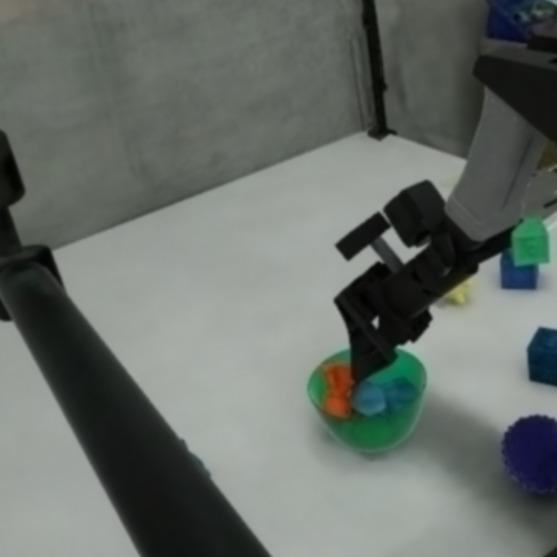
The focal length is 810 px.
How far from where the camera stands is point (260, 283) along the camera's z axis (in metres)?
1.480

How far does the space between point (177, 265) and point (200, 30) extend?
54.7cm

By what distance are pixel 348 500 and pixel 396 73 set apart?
147.0cm

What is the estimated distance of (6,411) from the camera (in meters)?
1.281

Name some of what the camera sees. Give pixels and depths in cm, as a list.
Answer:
- purple ball [540, 450]: 91.1 cm

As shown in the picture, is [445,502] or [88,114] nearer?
[445,502]

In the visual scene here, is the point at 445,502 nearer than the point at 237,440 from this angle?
Yes

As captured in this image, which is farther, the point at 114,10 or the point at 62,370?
the point at 114,10

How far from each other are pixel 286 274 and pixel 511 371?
484mm

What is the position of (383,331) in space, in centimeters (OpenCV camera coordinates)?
(13.6, 6.7, 105.8)

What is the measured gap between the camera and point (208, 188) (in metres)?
1.907

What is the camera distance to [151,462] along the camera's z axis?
24.0 centimetres

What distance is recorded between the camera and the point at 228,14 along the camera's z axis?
1769 millimetres

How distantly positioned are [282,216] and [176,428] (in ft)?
2.162

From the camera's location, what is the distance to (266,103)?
190.0cm

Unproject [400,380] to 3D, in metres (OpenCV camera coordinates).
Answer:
(0.161, 0.133, 1.083)

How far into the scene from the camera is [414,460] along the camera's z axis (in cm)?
103.3

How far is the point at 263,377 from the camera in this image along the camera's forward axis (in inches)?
48.65
